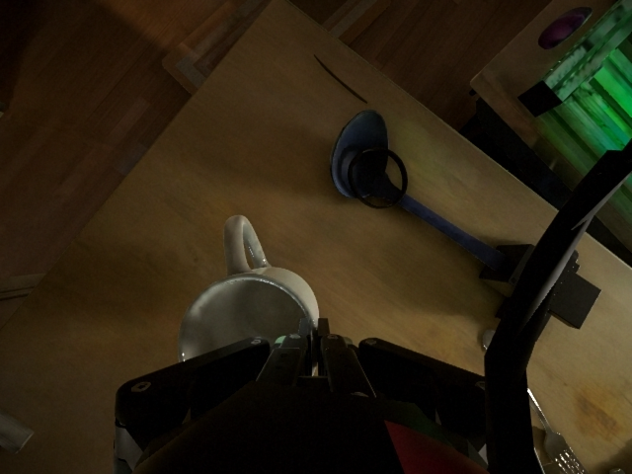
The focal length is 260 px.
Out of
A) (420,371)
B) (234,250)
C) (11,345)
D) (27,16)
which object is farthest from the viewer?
(27,16)

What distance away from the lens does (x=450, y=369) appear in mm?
93

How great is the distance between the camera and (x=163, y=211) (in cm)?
27.0

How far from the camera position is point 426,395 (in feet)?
0.34

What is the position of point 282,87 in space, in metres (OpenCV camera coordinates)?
(-0.037, -0.166, 0.283)

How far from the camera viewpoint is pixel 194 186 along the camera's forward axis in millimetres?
273

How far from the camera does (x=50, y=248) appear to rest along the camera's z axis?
1116 mm

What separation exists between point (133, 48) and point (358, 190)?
4.902ft

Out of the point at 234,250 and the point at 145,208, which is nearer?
the point at 234,250

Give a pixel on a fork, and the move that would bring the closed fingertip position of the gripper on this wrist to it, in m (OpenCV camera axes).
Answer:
(554, 450), offset (0.272, 0.180, 0.121)

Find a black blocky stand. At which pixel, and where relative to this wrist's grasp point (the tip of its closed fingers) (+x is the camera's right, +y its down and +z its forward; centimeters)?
(502, 260), offset (19.8, -3.9, 10.1)

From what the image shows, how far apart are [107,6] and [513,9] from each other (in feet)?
6.52

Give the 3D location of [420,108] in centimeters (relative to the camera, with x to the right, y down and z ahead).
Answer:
(12.0, -14.9, 29.5)

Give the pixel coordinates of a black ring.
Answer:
(364, 201)

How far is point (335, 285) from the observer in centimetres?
28.1

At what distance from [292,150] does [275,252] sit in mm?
114

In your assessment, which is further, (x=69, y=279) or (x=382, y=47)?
(x=382, y=47)

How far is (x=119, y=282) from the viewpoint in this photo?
0.26 meters

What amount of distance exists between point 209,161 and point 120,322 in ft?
0.62

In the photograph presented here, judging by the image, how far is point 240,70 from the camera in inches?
11.05
